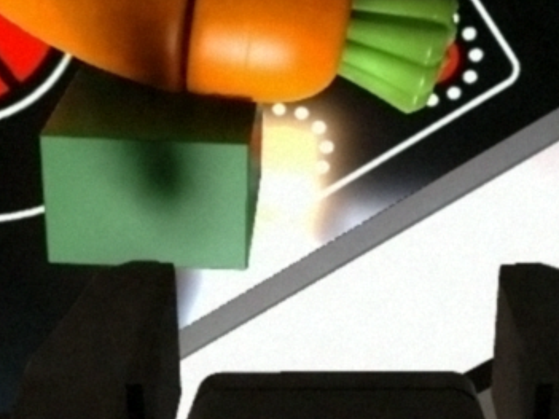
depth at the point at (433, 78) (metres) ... 0.193
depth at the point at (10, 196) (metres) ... 0.246
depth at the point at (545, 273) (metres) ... 0.172
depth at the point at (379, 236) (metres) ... 0.247
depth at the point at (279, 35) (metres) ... 0.187
